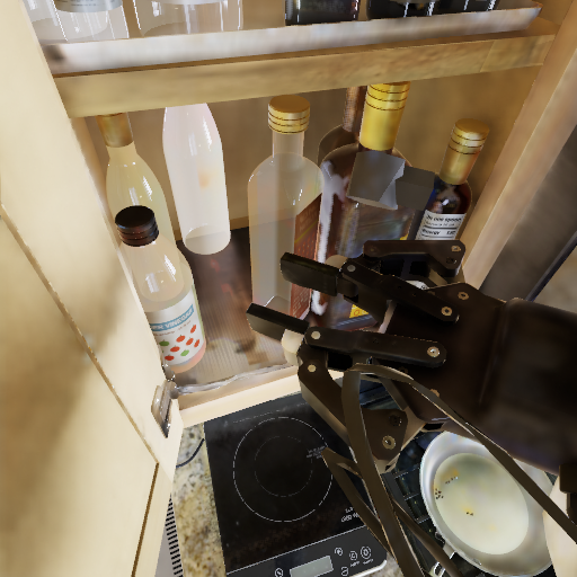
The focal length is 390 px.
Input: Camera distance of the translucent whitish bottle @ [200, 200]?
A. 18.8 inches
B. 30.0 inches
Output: A. 18.8 inches
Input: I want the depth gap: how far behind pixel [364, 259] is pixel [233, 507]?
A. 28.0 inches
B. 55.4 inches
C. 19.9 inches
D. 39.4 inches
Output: C. 19.9 inches
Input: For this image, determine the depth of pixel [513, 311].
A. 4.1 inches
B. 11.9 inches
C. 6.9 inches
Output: C. 6.9 inches
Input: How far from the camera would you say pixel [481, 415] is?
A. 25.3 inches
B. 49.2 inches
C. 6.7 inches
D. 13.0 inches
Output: C. 6.7 inches
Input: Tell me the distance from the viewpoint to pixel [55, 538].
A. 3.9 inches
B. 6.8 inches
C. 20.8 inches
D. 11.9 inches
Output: B. 6.8 inches
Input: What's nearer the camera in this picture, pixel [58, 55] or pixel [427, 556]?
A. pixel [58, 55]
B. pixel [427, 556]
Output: A. pixel [58, 55]
